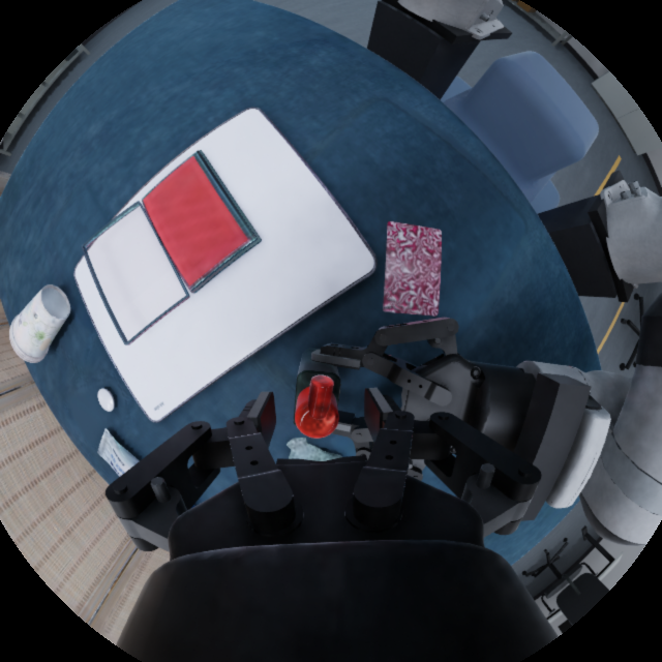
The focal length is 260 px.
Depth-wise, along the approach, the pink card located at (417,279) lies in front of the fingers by 9.1 cm.
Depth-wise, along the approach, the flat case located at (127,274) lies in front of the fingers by 7.5 cm.
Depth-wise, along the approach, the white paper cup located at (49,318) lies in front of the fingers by 5.2 cm.
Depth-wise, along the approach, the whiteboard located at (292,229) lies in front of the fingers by 8.7 cm.
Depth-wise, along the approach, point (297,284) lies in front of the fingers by 8.7 cm.
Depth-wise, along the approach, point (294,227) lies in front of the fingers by 8.7 cm.
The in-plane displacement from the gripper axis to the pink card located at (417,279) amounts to 9.2 cm right and 8.0 cm up.
